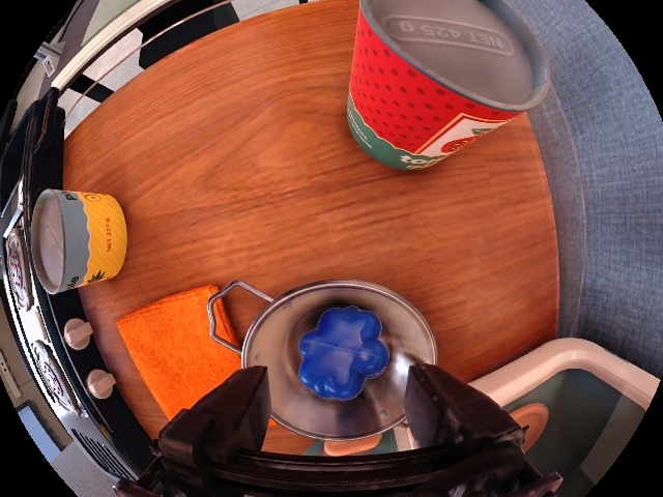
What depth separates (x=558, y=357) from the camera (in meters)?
0.110

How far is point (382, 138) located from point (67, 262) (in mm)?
175

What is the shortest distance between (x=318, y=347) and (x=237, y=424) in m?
0.063

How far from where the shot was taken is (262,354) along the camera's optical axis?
0.379 ft

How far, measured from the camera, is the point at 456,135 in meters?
0.067

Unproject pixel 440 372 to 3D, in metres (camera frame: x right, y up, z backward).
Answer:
(0.038, -0.043, -0.072)

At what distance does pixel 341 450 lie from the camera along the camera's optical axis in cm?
11.1

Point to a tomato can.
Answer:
[431, 78]

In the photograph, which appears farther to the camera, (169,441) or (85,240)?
(85,240)

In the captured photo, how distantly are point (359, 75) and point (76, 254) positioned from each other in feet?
0.546

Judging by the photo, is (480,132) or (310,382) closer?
(480,132)

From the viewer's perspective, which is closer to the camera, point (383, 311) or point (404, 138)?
point (404, 138)

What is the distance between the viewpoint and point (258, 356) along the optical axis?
0.111 metres

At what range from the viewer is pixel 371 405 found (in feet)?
0.406

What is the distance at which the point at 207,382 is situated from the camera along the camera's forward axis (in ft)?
0.428

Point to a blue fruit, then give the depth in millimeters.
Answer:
(352, 360), 96 millimeters

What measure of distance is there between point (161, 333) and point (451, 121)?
18.8 cm

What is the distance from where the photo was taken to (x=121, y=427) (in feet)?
0.394

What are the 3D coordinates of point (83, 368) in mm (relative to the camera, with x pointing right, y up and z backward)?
(-210, -101, -111)
